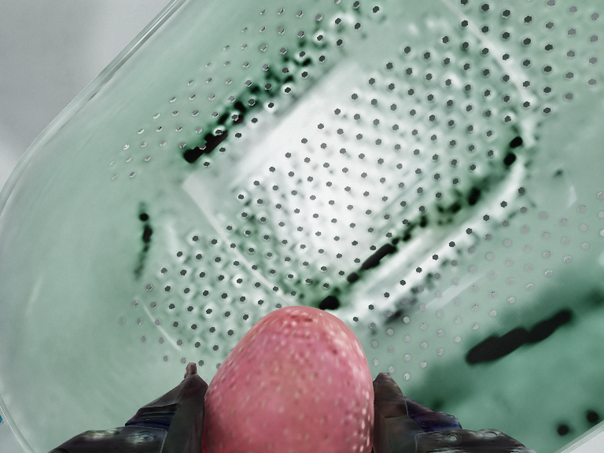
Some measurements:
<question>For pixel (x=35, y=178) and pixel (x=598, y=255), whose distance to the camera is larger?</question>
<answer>pixel (x=598, y=255)</answer>
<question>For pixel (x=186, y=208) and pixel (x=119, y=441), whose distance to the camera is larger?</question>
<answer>pixel (x=186, y=208)</answer>
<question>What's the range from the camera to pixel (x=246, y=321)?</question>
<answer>approximately 10.7 inches</answer>
